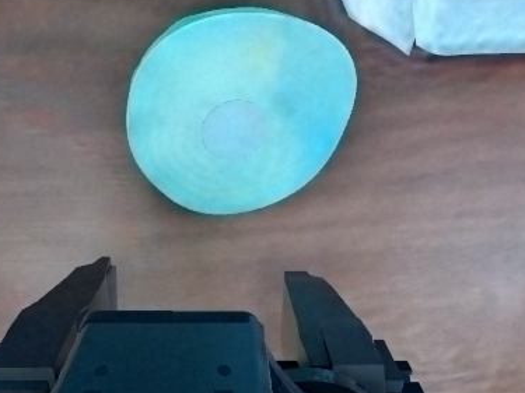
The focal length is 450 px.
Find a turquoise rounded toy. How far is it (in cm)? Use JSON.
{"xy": [200, 105], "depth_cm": 11.3}
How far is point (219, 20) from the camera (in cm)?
10.1
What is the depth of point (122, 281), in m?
0.171
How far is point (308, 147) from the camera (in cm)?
12.8
